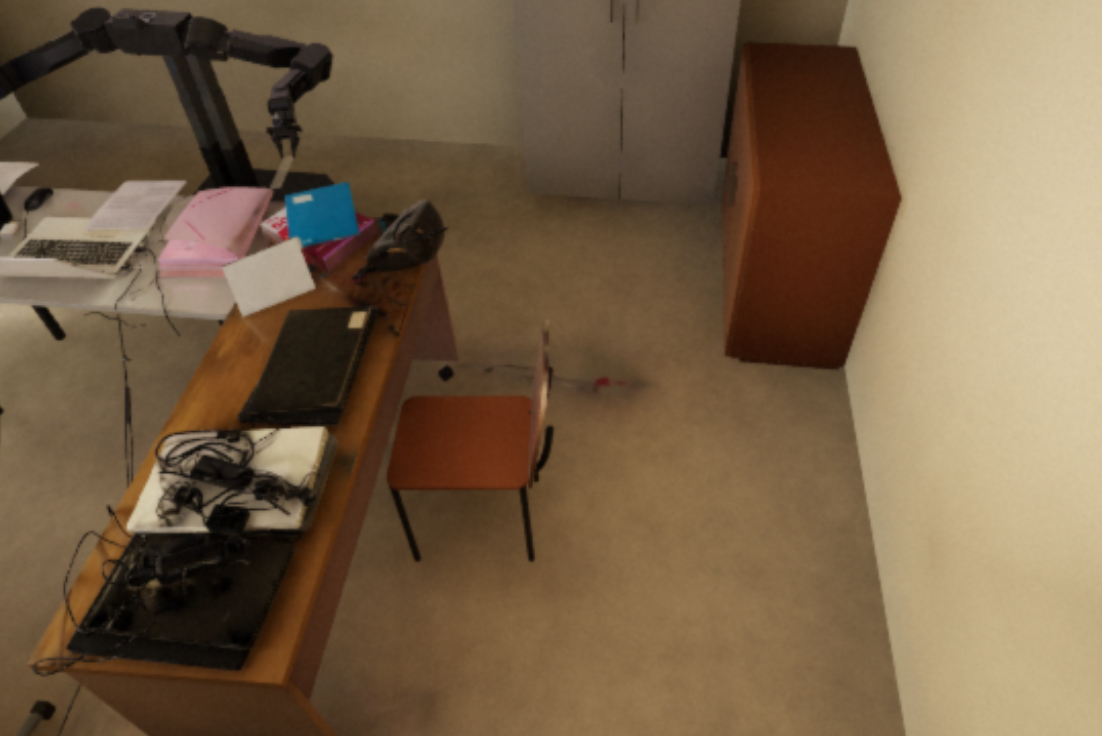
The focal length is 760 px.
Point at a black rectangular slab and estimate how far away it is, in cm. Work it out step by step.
Pixel: (181, 650)
Opposite edges: (69, 641), (245, 660)
Span in pixels = sqrt((245 - 69)**2 + (660 - 641)**2) = 177 px
Real span ~ 35.5 cm
Depth = focal length * real span / span in pixels = 760 * 35.5 / 177 = 152.4 cm
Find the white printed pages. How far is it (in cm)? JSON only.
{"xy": [140, 201], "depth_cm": 255.3}
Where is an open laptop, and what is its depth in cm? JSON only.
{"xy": [60, 247], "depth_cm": 237.7}
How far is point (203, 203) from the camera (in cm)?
237.1
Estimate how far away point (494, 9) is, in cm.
356.5
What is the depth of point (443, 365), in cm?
296.7
